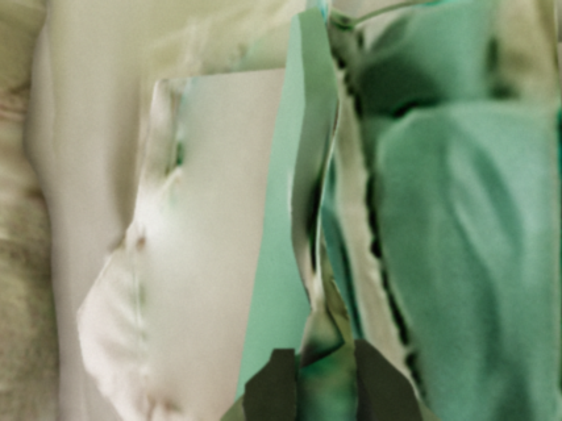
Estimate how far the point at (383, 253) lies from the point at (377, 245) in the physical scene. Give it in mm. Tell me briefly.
Approximately 3mm.

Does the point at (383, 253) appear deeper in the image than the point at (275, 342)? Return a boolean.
True

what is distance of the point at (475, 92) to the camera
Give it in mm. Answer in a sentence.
The camera is 144mm from the point at (475, 92).

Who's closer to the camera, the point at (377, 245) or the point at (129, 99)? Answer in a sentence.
The point at (377, 245) is closer to the camera.

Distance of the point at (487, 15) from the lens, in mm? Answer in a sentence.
The point at (487, 15) sits about 146mm away.

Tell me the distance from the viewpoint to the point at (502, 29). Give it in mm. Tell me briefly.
143mm, roughly.

